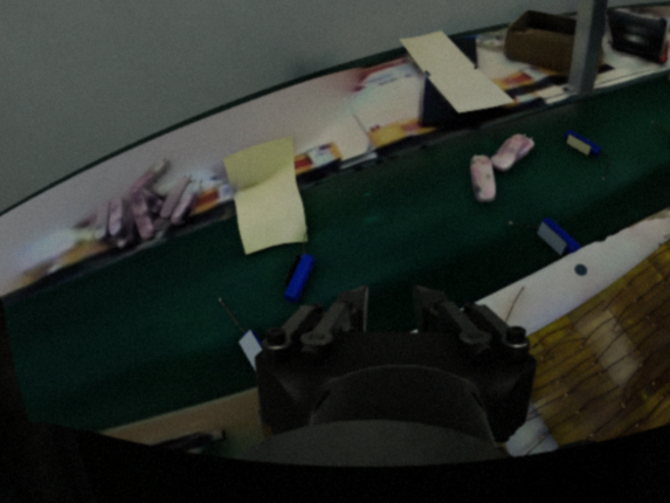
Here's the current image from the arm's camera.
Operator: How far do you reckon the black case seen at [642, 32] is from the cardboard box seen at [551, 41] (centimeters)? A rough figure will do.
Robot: 33 centimetres.
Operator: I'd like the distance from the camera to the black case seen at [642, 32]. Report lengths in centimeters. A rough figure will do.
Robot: 69 centimetres.
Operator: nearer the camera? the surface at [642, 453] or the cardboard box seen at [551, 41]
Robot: The surface at [642, 453].
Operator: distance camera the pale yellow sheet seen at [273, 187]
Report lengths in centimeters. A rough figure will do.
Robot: 64 centimetres.
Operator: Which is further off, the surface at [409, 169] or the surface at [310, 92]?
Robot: The surface at [310, 92].
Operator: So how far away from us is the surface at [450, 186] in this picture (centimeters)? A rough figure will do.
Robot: 59 centimetres.
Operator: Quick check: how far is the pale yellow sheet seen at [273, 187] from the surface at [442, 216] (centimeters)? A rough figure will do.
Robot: 26 centimetres.
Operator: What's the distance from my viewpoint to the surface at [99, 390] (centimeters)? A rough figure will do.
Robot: 50 centimetres.
